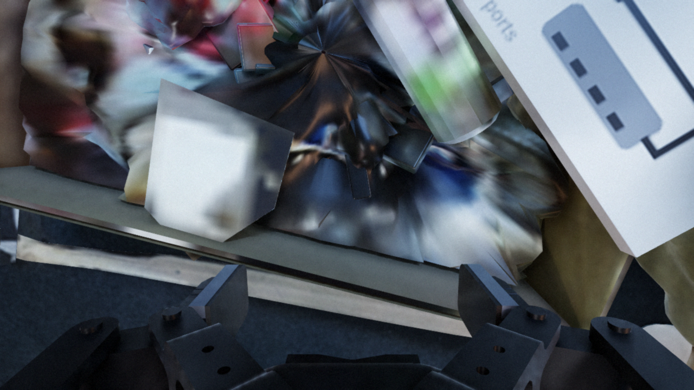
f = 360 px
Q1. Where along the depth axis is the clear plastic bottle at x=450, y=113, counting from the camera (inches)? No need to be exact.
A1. It's about 10in away.

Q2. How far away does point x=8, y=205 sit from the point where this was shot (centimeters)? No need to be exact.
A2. That's 25cm.

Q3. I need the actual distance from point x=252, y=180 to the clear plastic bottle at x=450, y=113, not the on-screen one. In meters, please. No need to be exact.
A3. Close to 0.15m.

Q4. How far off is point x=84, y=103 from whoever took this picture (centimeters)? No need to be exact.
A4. Maybe 29cm.

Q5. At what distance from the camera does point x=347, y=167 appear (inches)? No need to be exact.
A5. Depth: 12in.

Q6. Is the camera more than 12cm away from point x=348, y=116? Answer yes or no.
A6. Yes

